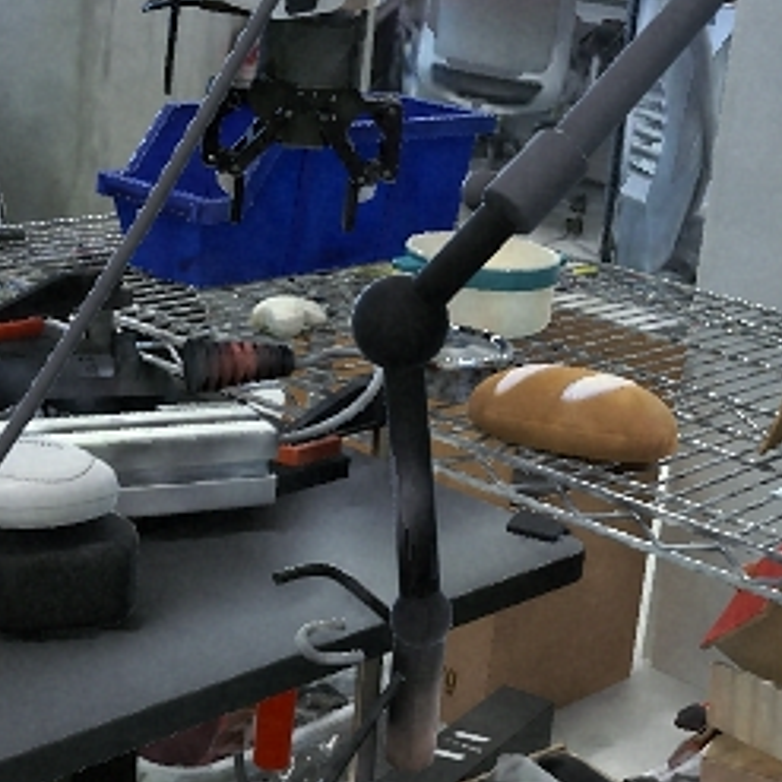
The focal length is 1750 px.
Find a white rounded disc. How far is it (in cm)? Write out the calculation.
Pixel: (52, 511)
Opposite edges: (47, 436), (47, 632)
Apparent size = 632 − 436 = 196 px
Real size ≈ 8.2 cm
Distance from the camera = focal length × real size / apparent size = 1750 × 8.2 / 196 = 73.2 cm
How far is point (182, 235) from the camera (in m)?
1.429
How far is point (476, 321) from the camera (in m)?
1.372
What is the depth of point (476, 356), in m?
1.223
